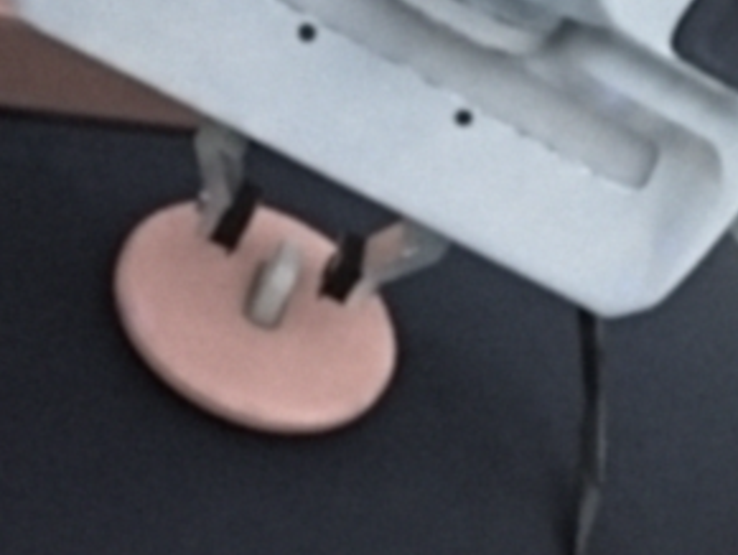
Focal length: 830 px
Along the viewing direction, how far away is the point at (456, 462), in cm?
Roughly 29.2cm.
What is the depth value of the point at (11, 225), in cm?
Roughly 27.3cm.
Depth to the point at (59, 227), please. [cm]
Roughly 28.2cm.
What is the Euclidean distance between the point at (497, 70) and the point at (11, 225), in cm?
Roughly 16.6cm.
